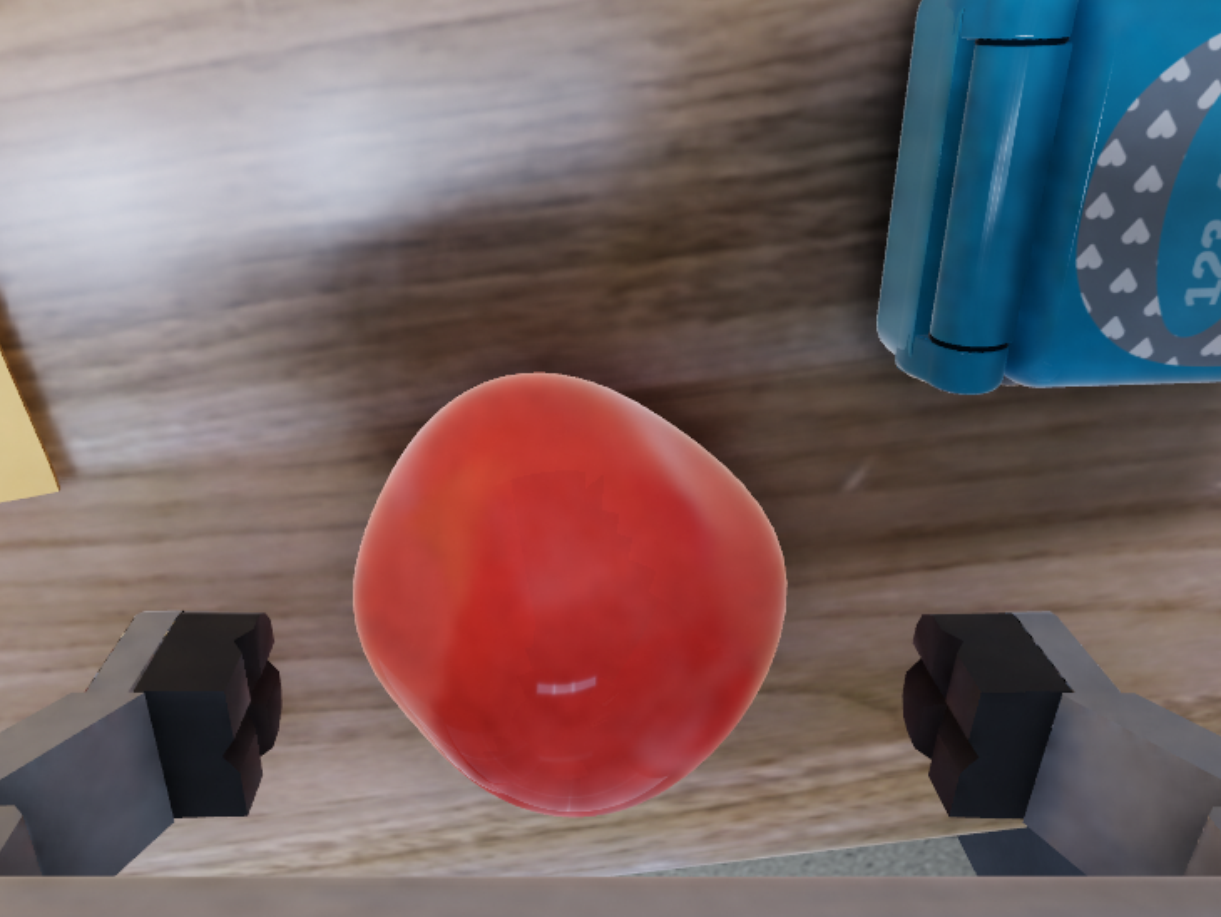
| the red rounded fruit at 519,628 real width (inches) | 2.2 |
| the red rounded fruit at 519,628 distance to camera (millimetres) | 107 |
